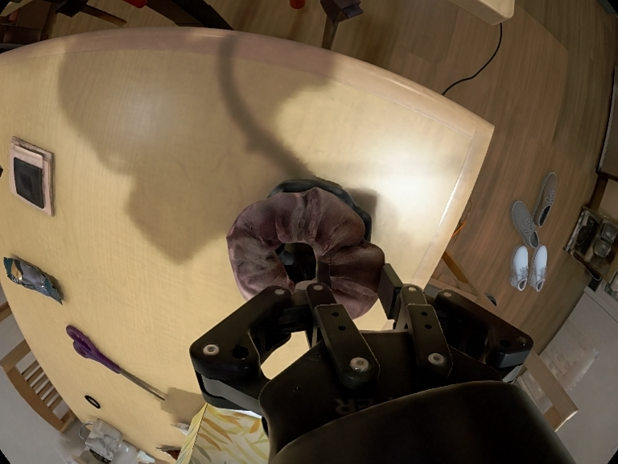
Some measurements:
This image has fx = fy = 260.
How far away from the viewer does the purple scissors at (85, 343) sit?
28.4 centimeters
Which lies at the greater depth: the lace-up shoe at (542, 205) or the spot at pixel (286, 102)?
the lace-up shoe at (542, 205)
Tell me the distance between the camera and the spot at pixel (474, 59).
73.0 centimeters
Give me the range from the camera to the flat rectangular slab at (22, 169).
16.5 centimeters
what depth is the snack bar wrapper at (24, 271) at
22.4 centimeters
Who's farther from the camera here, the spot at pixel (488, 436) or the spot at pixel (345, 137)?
the spot at pixel (345, 137)
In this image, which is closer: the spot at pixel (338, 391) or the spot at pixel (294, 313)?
the spot at pixel (338, 391)
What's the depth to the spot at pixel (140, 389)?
32.2 centimeters
